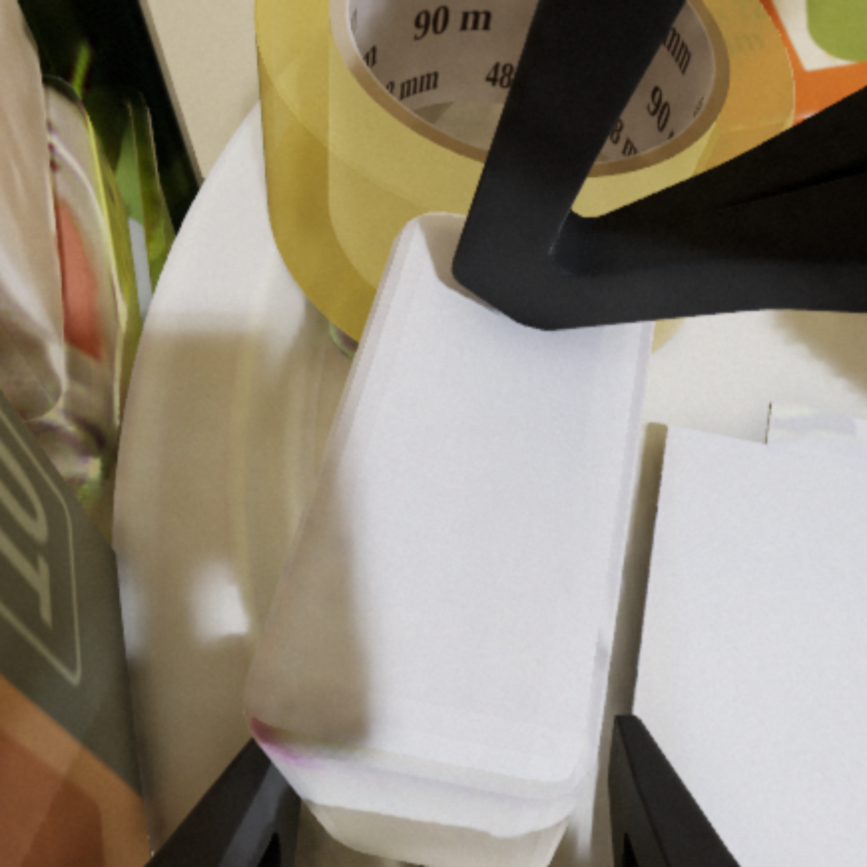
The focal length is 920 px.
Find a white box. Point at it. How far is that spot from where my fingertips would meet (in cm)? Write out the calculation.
Where the fingertips would meet: pixel (455, 742), depth ~ 13.0 cm
White box: pixel (397, 746), depth ~ 9.3 cm
Forward = object depth - fingertip depth = 9.3 - 13.0 = -3.7 cm
Right of the fingertips ~ -0.5 cm
Down from the fingertips ~ -1.0 cm
Total distance = sqrt(forward**2 + right**2 + down**2) = sqrt((-3.7)**2 + (-0.5)**2 + (-1.0)**2) = 3.9 cm
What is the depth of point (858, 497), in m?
0.183
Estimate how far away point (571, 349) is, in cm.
11.7
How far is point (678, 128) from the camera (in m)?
0.205
